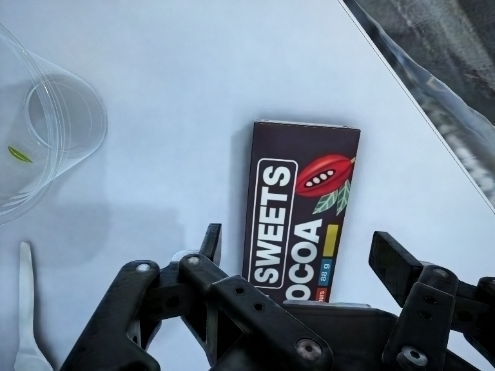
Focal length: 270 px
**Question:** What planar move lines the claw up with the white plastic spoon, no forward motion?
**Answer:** 21.6 centimetres left, then 13.2 centimetres down

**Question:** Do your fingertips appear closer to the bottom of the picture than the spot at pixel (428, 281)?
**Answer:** no

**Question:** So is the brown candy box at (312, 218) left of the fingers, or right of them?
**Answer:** right

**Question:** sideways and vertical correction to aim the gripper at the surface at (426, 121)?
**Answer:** 8.9 centimetres right, then 6.5 centimetres up

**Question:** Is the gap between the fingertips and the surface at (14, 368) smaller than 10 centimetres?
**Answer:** no

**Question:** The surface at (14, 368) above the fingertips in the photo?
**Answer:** no

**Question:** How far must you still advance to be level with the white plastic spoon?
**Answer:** 2.6 centimetres

